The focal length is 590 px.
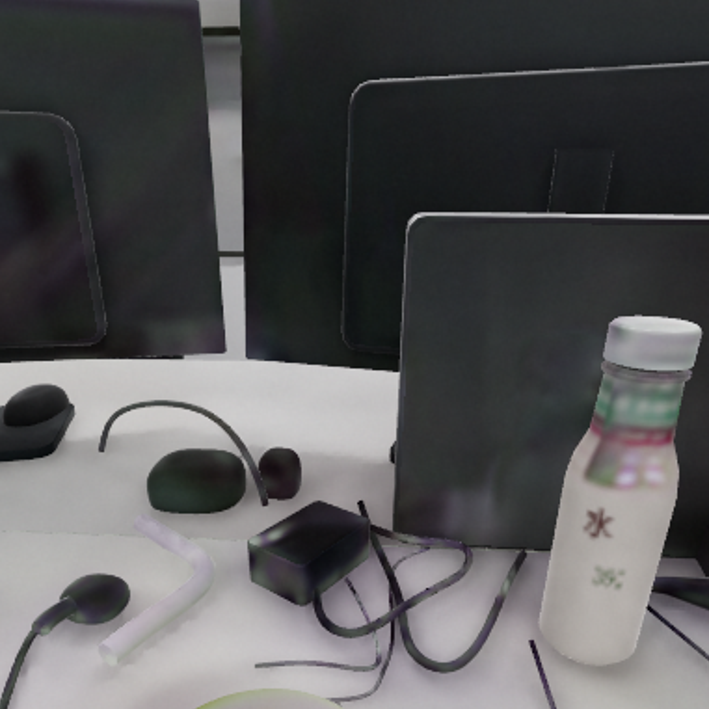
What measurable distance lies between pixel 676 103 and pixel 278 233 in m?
0.367

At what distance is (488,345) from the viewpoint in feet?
1.323

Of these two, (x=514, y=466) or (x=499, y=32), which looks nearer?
(x=514, y=466)

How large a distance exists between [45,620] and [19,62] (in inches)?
21.04

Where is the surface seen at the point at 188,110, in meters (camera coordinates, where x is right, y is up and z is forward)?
(-0.170, 0.235, 0.664)

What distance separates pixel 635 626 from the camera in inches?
12.21

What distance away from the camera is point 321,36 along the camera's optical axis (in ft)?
2.034

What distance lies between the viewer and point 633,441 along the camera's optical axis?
29.0cm

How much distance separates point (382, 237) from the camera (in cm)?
60.6

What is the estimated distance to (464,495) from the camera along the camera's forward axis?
1.409ft

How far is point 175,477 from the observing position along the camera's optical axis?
49.0 centimetres

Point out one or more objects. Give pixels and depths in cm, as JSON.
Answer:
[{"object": "black box", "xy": [324, 527], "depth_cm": 40.9}]

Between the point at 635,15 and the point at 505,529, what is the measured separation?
16.78 inches

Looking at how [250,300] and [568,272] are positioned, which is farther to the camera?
[250,300]

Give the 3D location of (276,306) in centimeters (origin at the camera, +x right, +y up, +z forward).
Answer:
(-8.5, 4.2, 66.0)

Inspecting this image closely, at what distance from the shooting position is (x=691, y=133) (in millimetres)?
524

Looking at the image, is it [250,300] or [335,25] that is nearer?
[335,25]

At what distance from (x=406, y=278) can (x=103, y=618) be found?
291 mm
